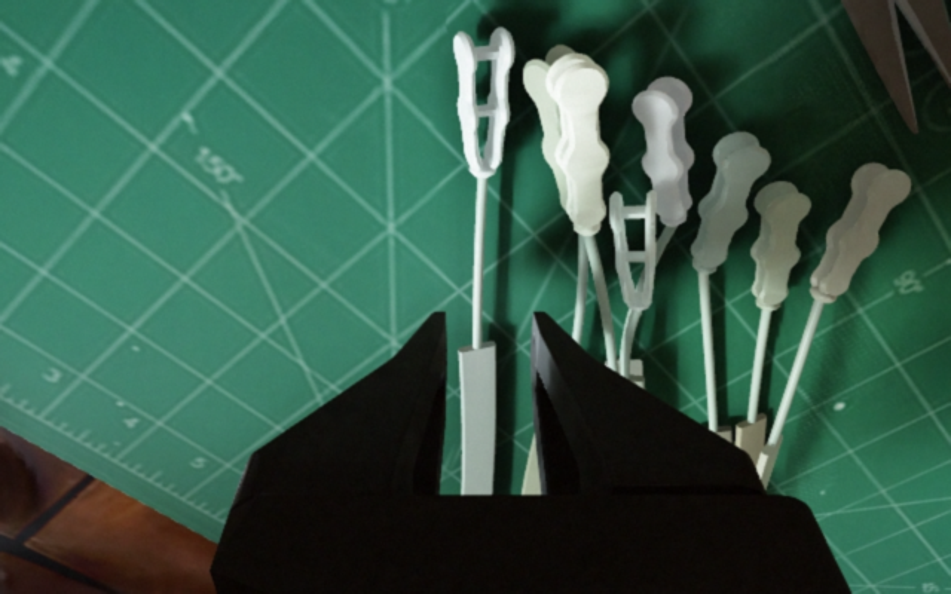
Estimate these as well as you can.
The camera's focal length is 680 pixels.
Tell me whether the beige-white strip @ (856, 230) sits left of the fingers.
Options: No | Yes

No

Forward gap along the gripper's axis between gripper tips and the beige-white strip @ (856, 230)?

0.4 inches

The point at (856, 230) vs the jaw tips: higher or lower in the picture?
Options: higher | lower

higher

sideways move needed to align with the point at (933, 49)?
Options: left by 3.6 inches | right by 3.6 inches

right by 3.6 inches

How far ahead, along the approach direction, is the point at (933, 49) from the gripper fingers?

0.6 inches

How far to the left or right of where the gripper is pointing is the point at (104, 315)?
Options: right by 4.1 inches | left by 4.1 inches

left by 4.1 inches

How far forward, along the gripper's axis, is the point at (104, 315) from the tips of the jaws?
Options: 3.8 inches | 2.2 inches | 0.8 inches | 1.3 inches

0.8 inches

